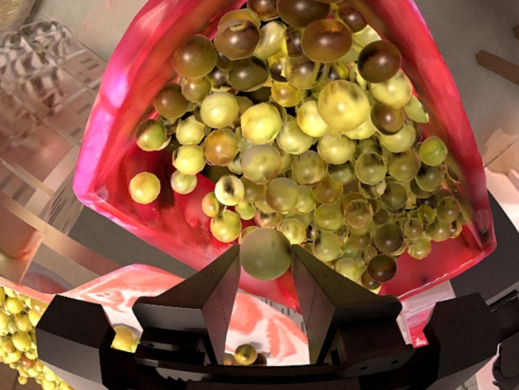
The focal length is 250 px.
The round fruit located at (261,259) has a width of 1 in.
The camera sees the small round fruits located at (342,147) at a depth of 8 in.
